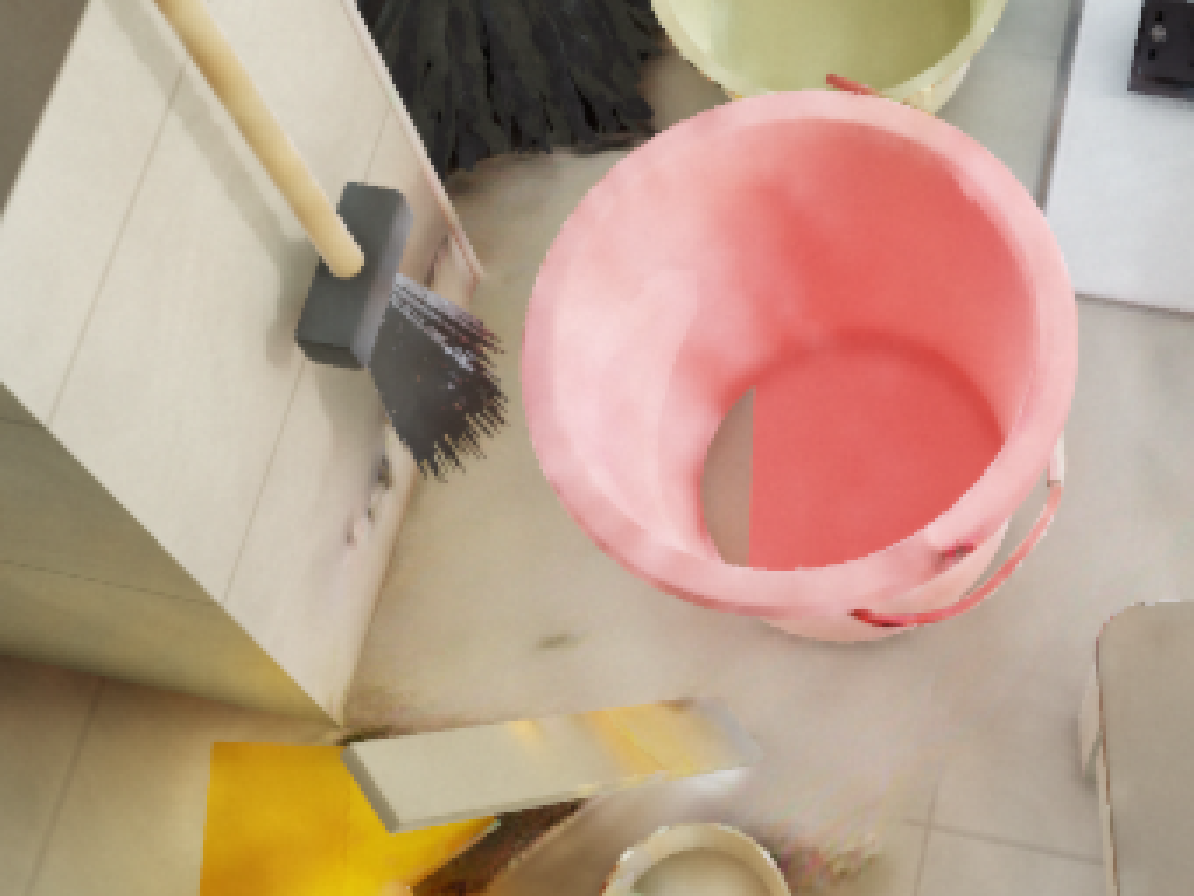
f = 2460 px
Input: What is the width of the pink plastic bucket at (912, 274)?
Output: approximately 0.35 m
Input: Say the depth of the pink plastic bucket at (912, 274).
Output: approximately 1.73 m
